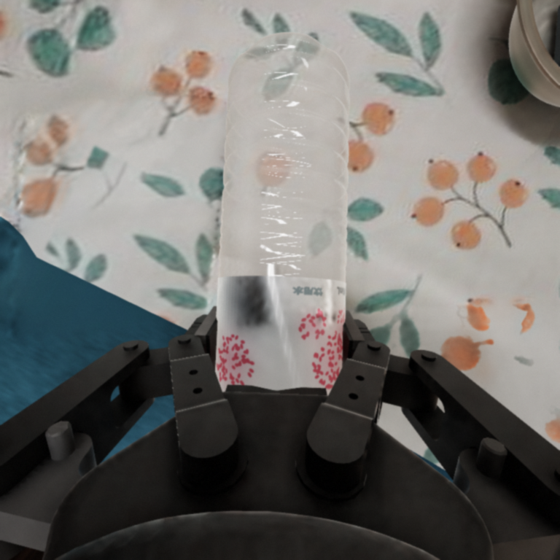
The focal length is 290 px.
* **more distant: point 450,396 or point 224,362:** point 224,362
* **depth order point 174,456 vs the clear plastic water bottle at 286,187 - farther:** the clear plastic water bottle at 286,187
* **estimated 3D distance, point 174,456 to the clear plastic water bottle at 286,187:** 9.9 centimeters
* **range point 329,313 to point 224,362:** 5.0 centimeters
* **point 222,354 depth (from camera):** 12.6 centimeters
